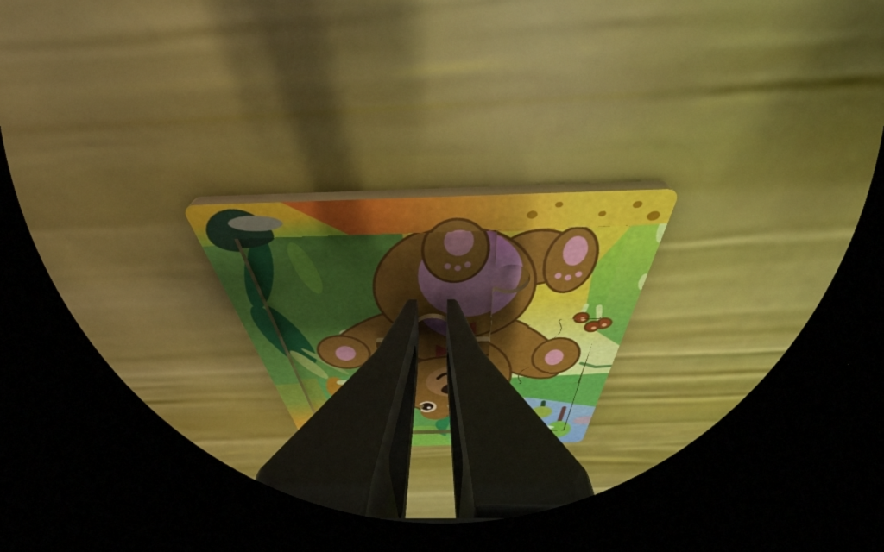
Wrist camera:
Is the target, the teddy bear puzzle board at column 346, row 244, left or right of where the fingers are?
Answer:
Going by the photo, left.
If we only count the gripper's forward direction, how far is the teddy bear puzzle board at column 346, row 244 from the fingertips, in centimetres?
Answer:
Close to 1.0 centimetres.
